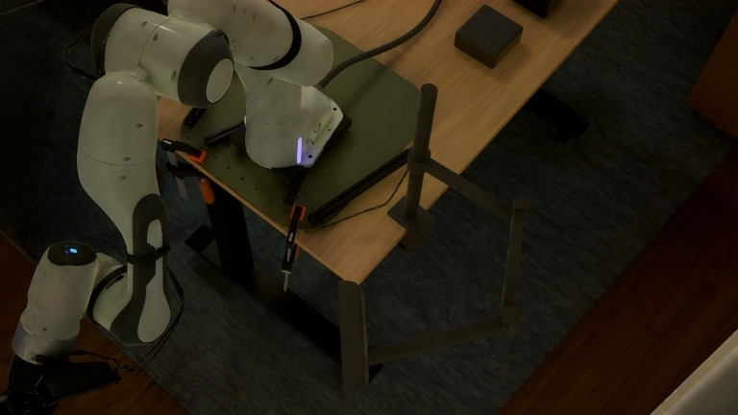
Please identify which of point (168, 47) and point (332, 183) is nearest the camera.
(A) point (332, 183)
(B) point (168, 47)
B
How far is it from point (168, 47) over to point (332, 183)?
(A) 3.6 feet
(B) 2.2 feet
B
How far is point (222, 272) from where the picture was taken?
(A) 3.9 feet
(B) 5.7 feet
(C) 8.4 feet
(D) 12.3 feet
C
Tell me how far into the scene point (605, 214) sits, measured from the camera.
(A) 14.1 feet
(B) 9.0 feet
B
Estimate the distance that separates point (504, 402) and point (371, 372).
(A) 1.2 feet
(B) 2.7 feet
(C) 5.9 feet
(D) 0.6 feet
A
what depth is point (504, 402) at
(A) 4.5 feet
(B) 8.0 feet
B
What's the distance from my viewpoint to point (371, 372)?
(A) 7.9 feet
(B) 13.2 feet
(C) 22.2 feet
A
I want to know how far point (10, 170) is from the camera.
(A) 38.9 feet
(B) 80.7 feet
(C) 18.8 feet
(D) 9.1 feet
D
